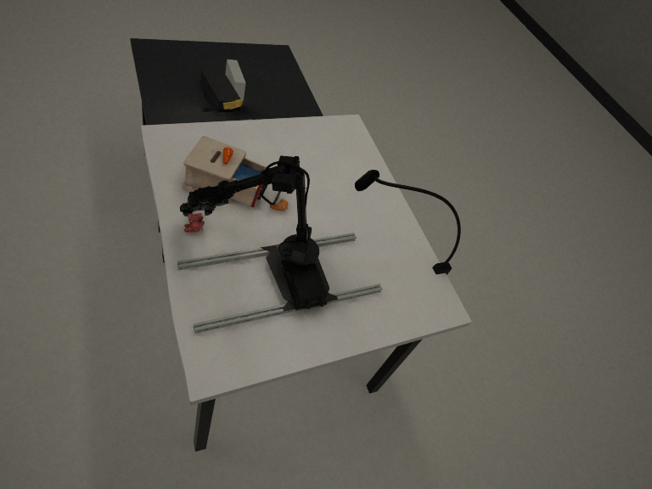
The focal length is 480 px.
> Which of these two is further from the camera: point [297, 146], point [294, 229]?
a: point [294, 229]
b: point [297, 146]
b
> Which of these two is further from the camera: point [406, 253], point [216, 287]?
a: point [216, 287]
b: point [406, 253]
b
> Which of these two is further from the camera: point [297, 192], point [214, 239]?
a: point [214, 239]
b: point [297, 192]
a
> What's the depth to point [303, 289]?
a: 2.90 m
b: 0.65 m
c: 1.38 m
c
